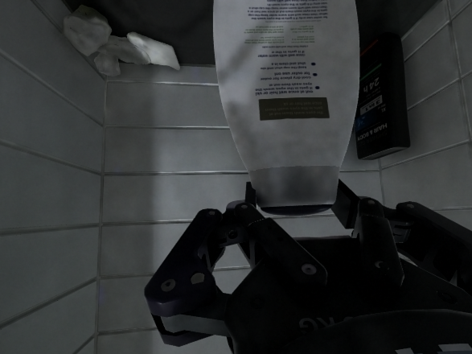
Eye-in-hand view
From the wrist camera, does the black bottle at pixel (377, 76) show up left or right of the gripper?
right
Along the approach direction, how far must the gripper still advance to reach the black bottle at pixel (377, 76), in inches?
7.4 inches
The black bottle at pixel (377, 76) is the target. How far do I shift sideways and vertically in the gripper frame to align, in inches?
right: 6.0 inches, up: 3.5 inches
